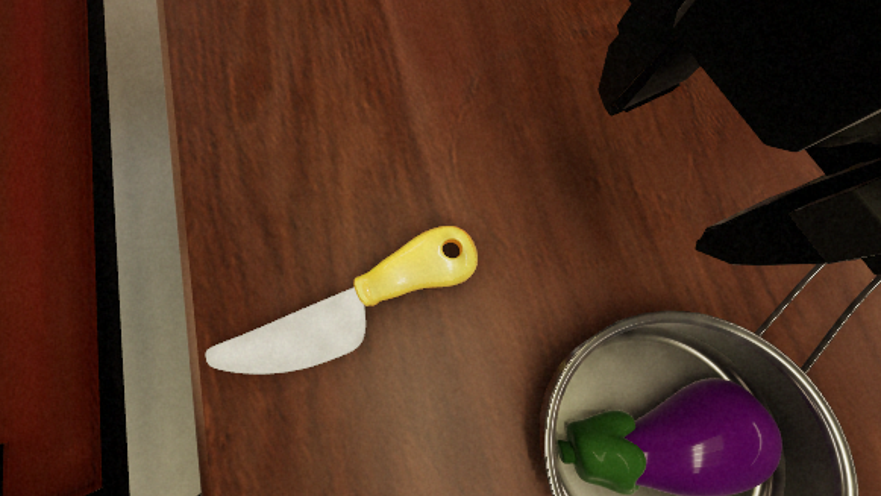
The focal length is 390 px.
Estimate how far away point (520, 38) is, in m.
0.206
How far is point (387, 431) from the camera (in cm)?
16.7
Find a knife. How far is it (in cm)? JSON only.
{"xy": [322, 329], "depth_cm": 17.3}
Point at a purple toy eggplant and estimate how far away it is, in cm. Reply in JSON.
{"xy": [617, 448], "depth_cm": 14.3}
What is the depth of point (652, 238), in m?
0.177
